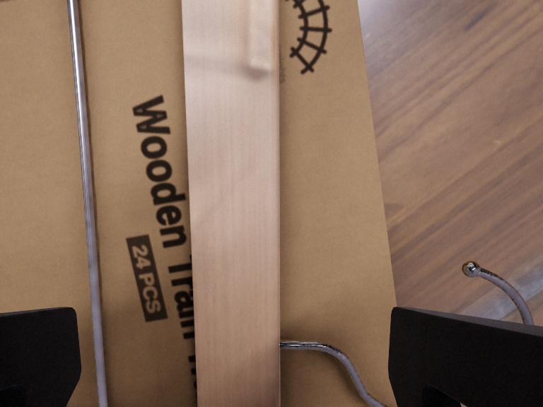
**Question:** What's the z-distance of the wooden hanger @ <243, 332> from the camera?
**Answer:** Looks like 115 mm.

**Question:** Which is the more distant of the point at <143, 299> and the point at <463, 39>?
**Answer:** The point at <463, 39> is further away.

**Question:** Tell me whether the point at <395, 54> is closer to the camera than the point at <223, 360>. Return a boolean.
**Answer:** False

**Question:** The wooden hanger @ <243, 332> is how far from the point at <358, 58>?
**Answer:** Just about 97 mm.

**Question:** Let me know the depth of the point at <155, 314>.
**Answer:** Roughly 127 mm.

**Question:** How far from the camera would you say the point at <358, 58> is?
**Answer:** Roughly 116 mm from the viewpoint.

